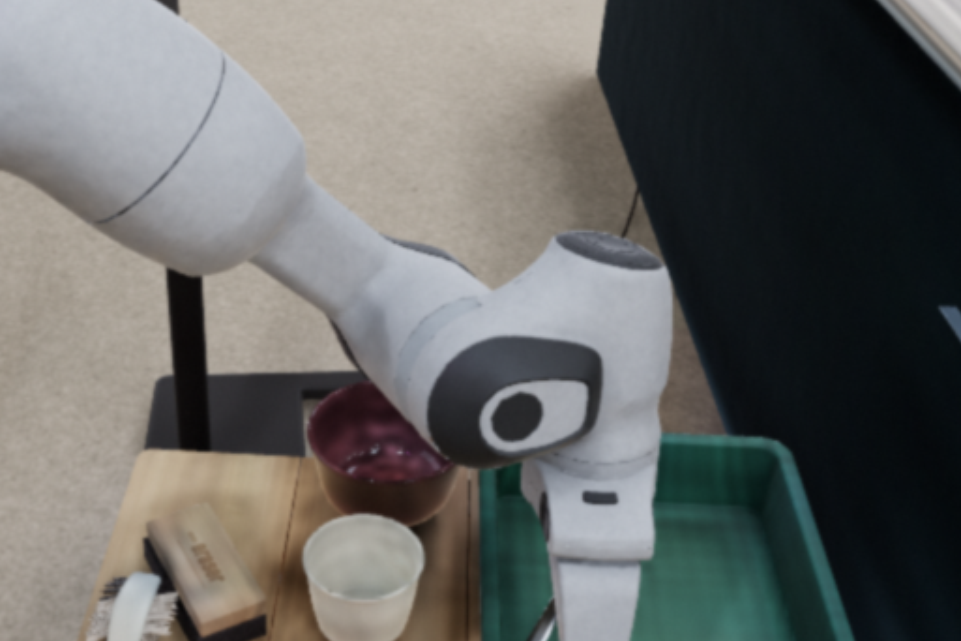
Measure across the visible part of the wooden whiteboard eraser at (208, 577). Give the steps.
Actual size ≈ 5.7 cm
Edge pixels: (178, 593), (243, 559)
Apparent size = √((243 - 178)² + (593 - 559)²) = 73 px
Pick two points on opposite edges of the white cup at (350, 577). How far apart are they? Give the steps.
Actual size ≈ 8.8 cm
Edge pixels: (303, 564), (413, 595)
Apparent size = √((413 - 303)² + (595 - 564)²) = 114 px
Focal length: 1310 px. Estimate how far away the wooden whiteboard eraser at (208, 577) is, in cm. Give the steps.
Distance = focal length × actual size / apparent size = 1310 × 5.7 / 73 = 102.3 cm
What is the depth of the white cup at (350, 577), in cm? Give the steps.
Distance = focal length × actual size / apparent size = 1310 × 8.8 / 114 = 101.1 cm
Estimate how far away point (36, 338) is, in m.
2.123
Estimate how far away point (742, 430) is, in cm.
191.3
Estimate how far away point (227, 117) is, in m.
0.624
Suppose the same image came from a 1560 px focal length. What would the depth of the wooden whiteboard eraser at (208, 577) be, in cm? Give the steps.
Distance = focal length × actual size / apparent size = 1560 × 5.7 / 73 = 121.8 cm
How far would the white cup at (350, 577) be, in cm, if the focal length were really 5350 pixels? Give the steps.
Distance = focal length × actual size / apparent size = 5350 × 8.8 / 114 = 413.0 cm
